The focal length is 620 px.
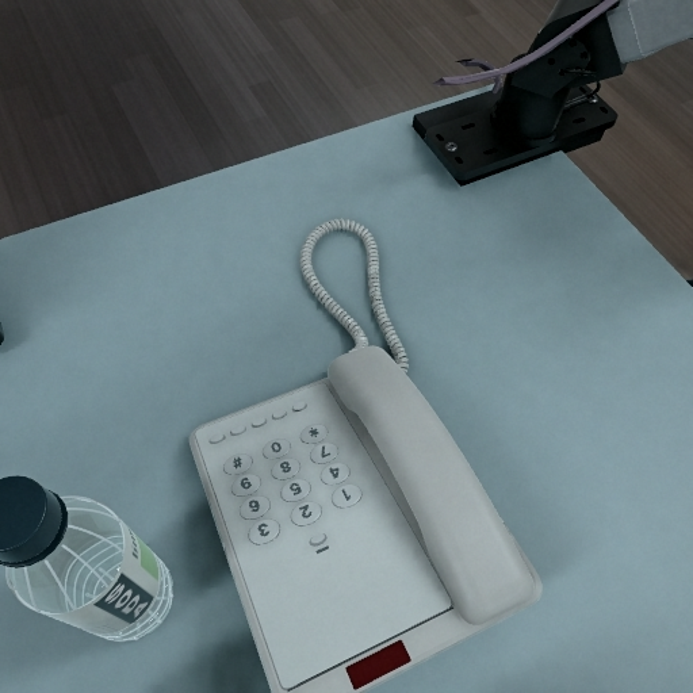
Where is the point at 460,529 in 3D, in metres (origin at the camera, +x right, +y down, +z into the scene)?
(0.065, 0.105, 0.356)

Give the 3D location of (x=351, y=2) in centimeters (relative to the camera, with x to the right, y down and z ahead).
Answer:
(1.6, -113.3, 205.2)

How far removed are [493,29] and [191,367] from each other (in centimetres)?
192.4

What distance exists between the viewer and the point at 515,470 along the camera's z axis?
469mm

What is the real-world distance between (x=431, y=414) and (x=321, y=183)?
0.996ft

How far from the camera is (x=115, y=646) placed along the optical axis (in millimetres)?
397

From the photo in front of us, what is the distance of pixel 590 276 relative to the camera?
0.57 meters

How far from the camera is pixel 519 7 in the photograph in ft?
6.82

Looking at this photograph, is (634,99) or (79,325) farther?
(634,99)

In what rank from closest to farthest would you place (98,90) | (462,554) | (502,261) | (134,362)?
(462,554) → (134,362) → (502,261) → (98,90)

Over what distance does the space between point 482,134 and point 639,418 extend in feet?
1.03

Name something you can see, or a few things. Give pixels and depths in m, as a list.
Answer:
- white coiled phone cord [307,265]: 0.549 m
- white telephone [492,554]: 0.351 m
- clear water bottle [69,546]: 0.269 m

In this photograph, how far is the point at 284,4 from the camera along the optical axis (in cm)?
202.9

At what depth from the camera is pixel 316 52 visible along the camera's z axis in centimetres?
190.8

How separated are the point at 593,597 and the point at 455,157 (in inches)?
15.84

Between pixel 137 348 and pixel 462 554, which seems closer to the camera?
pixel 462 554

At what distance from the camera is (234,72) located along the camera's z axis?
1842 millimetres

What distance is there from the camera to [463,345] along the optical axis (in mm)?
523
